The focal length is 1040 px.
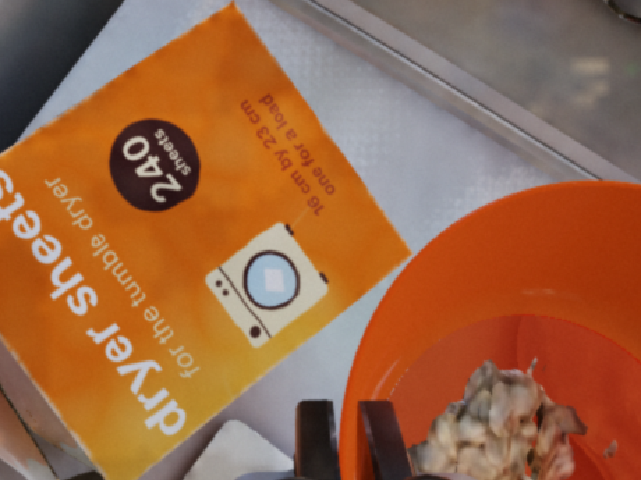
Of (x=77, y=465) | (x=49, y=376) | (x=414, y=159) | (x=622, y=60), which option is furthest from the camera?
(x=414, y=159)

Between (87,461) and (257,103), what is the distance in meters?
0.13

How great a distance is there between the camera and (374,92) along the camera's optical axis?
22.06 inches

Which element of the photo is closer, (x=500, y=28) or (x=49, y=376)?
(x=49, y=376)

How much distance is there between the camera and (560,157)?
0.56 meters

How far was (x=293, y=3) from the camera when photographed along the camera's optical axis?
55.8cm

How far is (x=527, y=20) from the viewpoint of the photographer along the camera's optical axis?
0.52 m

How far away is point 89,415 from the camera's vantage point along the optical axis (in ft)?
1.01

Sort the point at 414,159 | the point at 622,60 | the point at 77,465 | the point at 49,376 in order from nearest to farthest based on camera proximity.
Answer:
the point at 49,376 < the point at 77,465 < the point at 622,60 < the point at 414,159

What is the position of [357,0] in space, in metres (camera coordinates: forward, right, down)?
(0.545, 0.019, -0.126)

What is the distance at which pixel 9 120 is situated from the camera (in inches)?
27.98

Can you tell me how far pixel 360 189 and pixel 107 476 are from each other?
12.2cm

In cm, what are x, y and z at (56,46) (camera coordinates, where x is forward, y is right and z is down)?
(71.8, -18.5, -13.6)

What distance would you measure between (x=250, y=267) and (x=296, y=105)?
5.7 centimetres

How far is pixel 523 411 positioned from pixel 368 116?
0.34 meters

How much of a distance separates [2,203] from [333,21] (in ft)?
0.93

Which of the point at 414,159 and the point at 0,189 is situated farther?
the point at 414,159

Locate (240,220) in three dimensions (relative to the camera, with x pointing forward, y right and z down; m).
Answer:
(0.330, -0.026, -0.006)

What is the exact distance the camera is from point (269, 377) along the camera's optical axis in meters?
0.50

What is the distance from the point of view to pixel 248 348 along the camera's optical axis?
12.80 inches

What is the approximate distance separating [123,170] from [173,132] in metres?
0.02

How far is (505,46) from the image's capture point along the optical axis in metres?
0.53

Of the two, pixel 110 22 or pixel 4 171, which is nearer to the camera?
pixel 4 171
